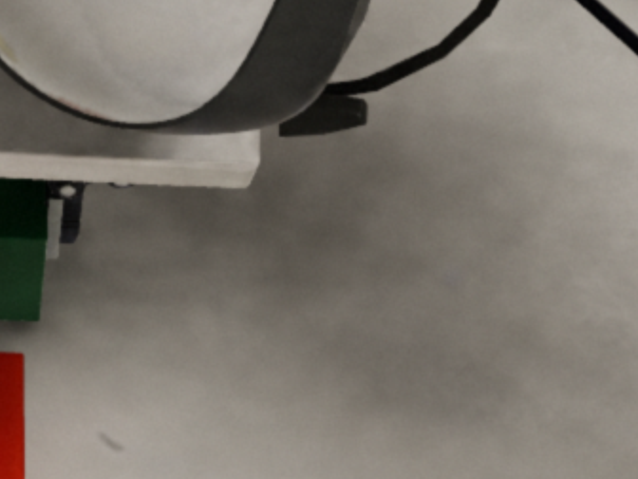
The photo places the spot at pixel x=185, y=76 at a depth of 39.5 centimeters.
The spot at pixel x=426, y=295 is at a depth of 74.0 centimeters.
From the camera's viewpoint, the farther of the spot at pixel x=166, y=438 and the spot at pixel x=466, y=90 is the spot at pixel x=466, y=90.
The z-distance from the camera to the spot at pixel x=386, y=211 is 76.1 centimeters.
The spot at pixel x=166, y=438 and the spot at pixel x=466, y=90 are 20.9 centimeters apart.
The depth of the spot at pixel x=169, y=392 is 69.5 centimeters.
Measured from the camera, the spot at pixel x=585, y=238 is 77.0 centimeters away.
